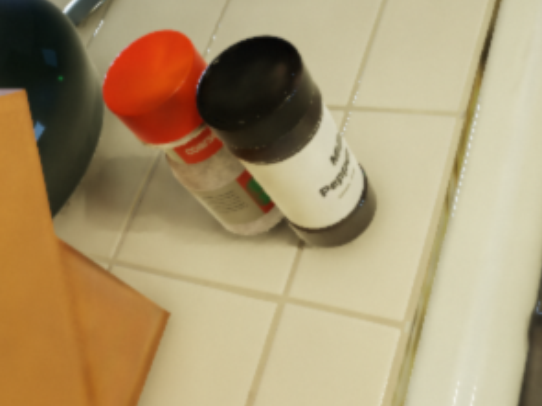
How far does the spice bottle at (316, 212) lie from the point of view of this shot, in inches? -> 11.7 inches.
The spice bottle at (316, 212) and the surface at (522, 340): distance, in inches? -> 3.9 inches.
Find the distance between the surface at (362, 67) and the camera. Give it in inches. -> 14.8 inches.
